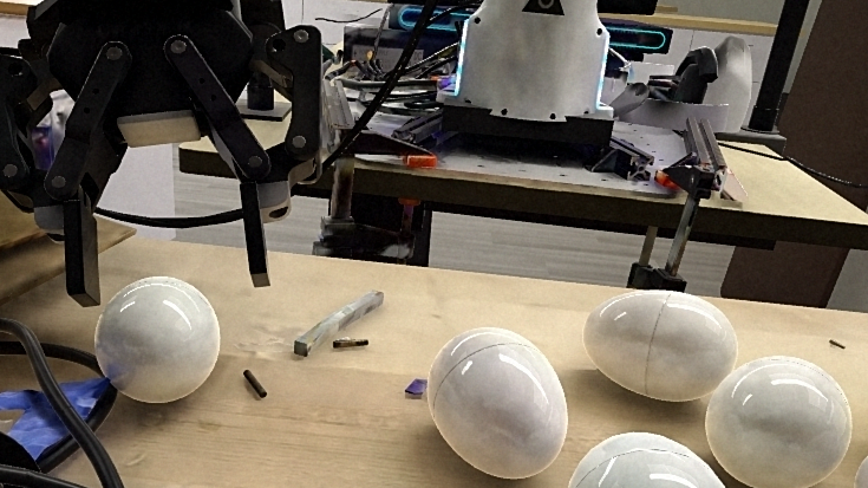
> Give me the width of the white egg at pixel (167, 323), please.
~4.4 cm
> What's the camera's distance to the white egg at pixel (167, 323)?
~27.4 cm
